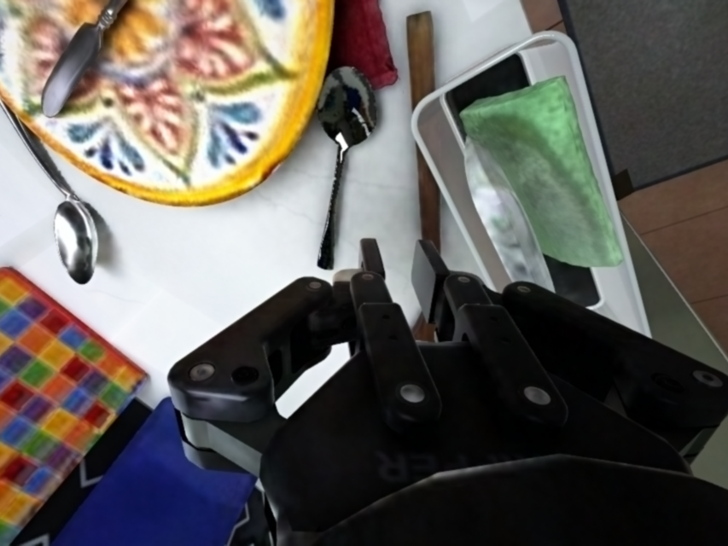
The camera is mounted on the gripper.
<question>What's the distance to the silver spoon at x=73, y=244 from the camera position? [centimeters]</question>
<answer>Looks like 35.2 cm.</answer>
<question>Which of the brown wooden spoon at x=420, y=54 or the surface at x=240, y=291 is the shorter distance from the camera?</question>
<answer>Closer: the brown wooden spoon at x=420, y=54</answer>
<question>How much distance separates the camera from the silver cutlery handle at x=64, y=80? [centimeters]</question>
<answer>That's 23.6 cm.</answer>
<question>I want to know how far the surface at x=649, y=89 is from the camera. [centimeters]</question>
<answer>Roughly 98.9 cm.</answer>
<question>What's the extra depth of the surface at x=101, y=275 beyond the surface at x=220, y=448? [centimeters]</question>
<answer>31.9 cm farther.</answer>
